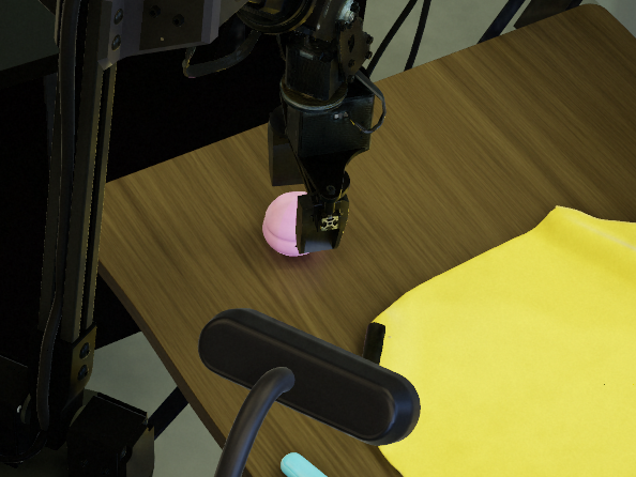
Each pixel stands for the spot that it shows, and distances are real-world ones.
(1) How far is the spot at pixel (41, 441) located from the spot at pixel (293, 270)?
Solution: 1 foot
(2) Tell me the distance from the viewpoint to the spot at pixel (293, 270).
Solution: 5 feet
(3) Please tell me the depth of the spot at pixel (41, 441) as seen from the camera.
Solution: 4 feet
